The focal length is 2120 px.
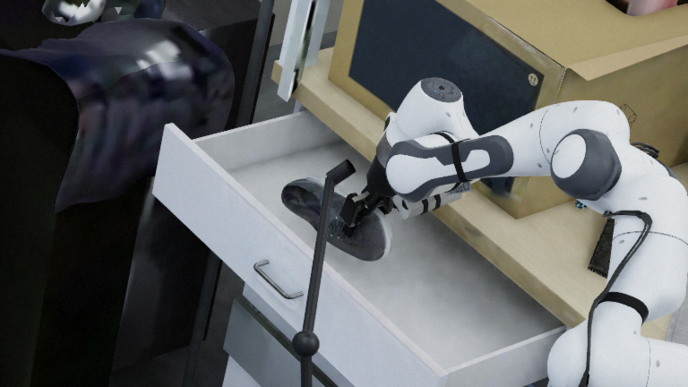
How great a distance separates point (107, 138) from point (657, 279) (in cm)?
127.8

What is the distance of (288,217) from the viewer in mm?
3883

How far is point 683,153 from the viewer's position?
156.28 inches

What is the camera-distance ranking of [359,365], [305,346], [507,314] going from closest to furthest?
[305,346]
[359,365]
[507,314]

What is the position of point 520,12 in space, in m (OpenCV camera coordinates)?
(0.303, -0.311, 3.654)

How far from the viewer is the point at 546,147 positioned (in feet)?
10.57

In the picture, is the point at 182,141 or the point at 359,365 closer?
the point at 359,365

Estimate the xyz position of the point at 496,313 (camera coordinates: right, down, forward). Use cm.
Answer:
(27.1, 21.2, 377.0)

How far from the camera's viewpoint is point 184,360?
4.67 meters

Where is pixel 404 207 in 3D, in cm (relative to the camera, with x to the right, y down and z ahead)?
(10.0, 2.3, 350.0)

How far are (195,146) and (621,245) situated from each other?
103.6 cm

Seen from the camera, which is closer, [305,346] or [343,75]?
[305,346]

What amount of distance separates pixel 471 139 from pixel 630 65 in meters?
0.41

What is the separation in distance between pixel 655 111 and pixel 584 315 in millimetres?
464

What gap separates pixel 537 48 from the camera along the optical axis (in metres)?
3.56

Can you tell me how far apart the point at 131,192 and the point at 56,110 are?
26.3 cm

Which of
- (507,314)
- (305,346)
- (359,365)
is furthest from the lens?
(507,314)

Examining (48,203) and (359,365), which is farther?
(48,203)

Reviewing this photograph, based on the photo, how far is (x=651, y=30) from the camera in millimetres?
3697

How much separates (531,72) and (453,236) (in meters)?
0.47

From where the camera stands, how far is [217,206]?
376.0 centimetres

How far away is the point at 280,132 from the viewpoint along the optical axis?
3999 mm

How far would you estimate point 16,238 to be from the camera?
13.401 ft
